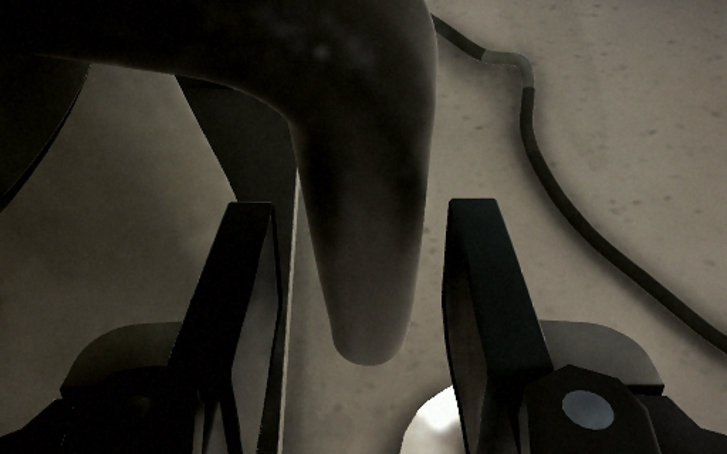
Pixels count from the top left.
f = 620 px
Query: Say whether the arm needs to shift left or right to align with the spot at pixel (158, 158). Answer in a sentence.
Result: The lateral correction needed for the spot at pixel (158, 158) is to the left.
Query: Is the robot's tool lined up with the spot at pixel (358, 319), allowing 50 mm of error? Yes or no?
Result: yes
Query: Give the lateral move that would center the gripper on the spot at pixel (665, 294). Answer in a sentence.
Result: The horizontal offset in the image from the tool tip to the spot at pixel (665, 294) is 126 mm right.
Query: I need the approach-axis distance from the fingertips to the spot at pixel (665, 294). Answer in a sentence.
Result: The approach-axis offset between the TCP and the spot at pixel (665, 294) is 119 mm.
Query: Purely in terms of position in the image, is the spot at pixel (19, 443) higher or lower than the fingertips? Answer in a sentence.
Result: The spot at pixel (19, 443) is lower in the image.
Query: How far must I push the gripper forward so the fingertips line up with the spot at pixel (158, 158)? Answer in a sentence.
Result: The forward offset of the spot at pixel (158, 158) from the gripper's fingertips along the tool axis is 10 mm.
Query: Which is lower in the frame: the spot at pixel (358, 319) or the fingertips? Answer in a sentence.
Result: The spot at pixel (358, 319) is lower in the frame.
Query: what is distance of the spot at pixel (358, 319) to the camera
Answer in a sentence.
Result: Looking through the camera, the spot at pixel (358, 319) is about 119 mm away.
